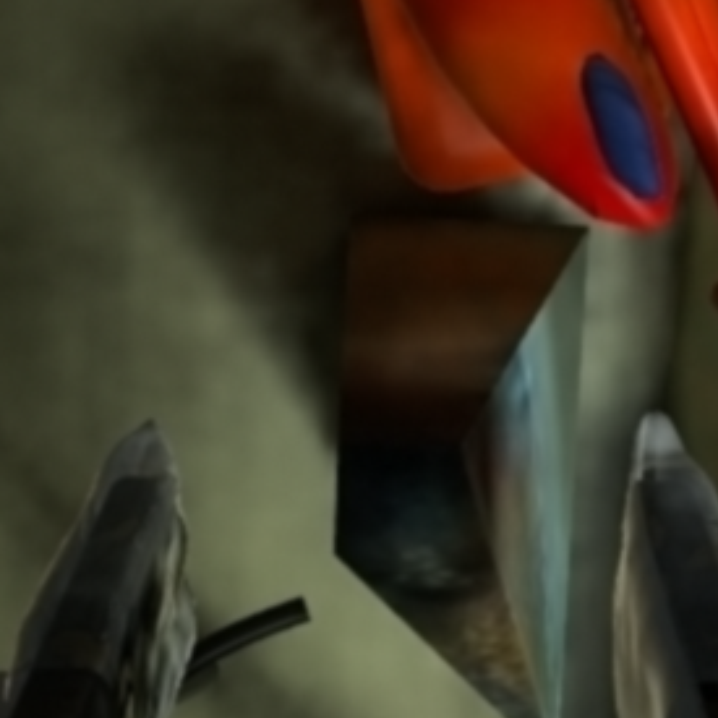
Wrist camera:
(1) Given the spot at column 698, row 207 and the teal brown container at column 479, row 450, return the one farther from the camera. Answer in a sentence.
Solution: Of the spot at column 698, row 207 and the teal brown container at column 479, row 450, the camera is farther from the spot at column 698, row 207.
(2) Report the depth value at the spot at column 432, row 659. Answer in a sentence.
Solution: The spot at column 432, row 659 has a depth from the camera of 12.9 inches.
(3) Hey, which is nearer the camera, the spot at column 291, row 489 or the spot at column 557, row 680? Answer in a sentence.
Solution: Comparing the spot at column 291, row 489 and the spot at column 557, row 680, the smaller distance from the camera belongs to the spot at column 557, row 680.
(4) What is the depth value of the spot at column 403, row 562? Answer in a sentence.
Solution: From the lens, the spot at column 403, row 562 is about 6.0 inches away.
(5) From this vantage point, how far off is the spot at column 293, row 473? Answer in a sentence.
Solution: From the viewpoint of this photo, the spot at column 293, row 473 is 12.3 inches away.
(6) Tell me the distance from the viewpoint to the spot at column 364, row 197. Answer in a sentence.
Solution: The camera sees the spot at column 364, row 197 at a depth of 11.3 inches.
